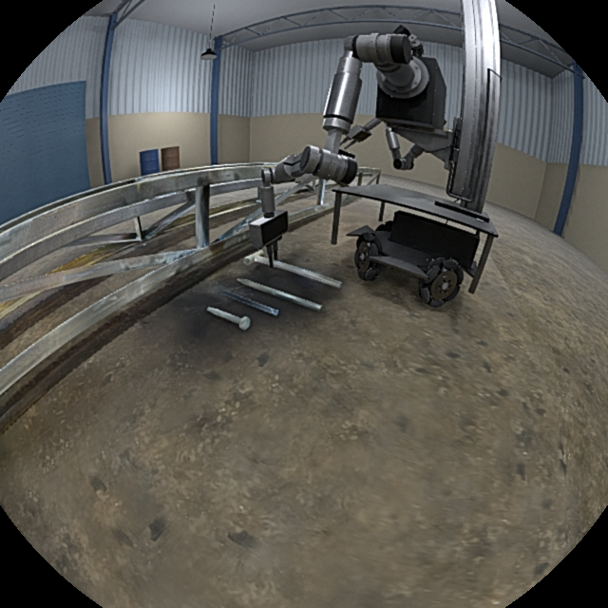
**Question:** Is the point at column 526, row 458 nearer to the camera than the point at column 447, row 323, or the other way round?
**Answer:** Between the point at column 447, row 323 and the point at column 526, row 458, the one that comes first in depth is the point at column 526, row 458.

**Question:** The point at column 238, row 473 or the point at column 252, row 379: which one is nearer the camera?
**Answer:** Of the point at column 238, row 473 and the point at column 252, row 379, the one in front from the camera's view is the point at column 238, row 473.

**Question:** How far does the point at column 238, row 473 sit from the point at column 546, row 428?
**Answer:** The distance separating the point at column 546, row 428 and the point at column 238, row 473 is roughly 725 millimeters.

**Question:** Which sits further from the lens, the point at column 546, row 428 or the point at column 41, row 370?
**Answer:** Seen from the camera, of the point at column 41, row 370 and the point at column 546, row 428 the further one is the point at column 41, row 370.

